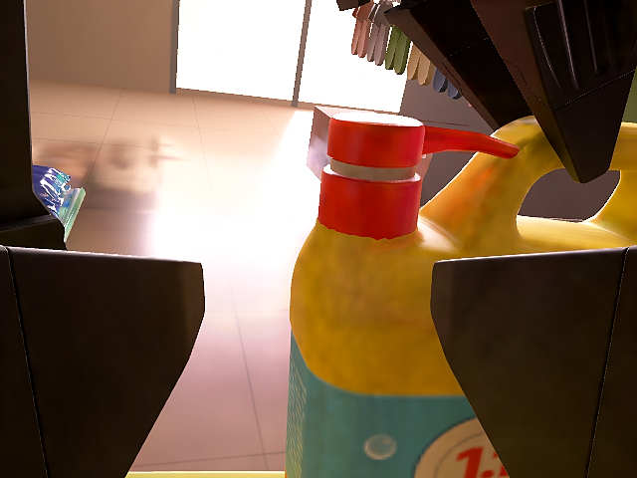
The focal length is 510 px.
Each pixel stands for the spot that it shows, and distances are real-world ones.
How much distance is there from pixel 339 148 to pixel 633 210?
125 millimetres

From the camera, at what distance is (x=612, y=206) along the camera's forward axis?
0.680 feet

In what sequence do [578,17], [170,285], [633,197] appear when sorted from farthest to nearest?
[633,197] > [578,17] > [170,285]

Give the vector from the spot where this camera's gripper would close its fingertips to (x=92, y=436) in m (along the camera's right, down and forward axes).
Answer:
(-0.026, 0.014, -0.040)

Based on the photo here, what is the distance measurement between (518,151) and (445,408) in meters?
0.08

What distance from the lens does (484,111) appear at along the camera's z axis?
0.606 feet

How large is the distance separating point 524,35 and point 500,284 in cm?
8.6

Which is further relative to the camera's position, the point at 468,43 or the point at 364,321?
the point at 468,43

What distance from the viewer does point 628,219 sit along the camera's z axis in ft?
0.66

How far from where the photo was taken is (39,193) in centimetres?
175.5

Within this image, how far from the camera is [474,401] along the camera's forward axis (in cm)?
7.6

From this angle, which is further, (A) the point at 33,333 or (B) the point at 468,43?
(B) the point at 468,43

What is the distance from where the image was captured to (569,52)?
13.9 cm

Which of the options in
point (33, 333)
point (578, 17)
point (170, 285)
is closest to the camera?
point (33, 333)

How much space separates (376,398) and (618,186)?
0.13 metres

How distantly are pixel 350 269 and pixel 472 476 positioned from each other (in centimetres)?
8.4

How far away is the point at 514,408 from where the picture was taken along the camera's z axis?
0.212 ft

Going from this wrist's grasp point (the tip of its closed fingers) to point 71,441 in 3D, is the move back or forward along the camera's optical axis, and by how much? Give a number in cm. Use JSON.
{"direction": "back", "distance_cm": 4.4}

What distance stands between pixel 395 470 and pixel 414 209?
0.277ft

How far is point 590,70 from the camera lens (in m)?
0.14

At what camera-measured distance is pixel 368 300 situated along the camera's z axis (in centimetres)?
14.9

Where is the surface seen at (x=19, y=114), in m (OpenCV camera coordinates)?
(-0.192, -0.080, 0.330)

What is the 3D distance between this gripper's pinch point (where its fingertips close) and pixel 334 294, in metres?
0.06

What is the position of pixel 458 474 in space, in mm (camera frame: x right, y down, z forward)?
(46, 78, 170)

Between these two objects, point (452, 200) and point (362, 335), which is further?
point (452, 200)

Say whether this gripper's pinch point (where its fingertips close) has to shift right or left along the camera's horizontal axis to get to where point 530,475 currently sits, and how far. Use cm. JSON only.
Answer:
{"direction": "right", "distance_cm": 2.5}

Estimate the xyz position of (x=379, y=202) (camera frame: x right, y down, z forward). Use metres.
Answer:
(0.018, -0.011, 0.150)
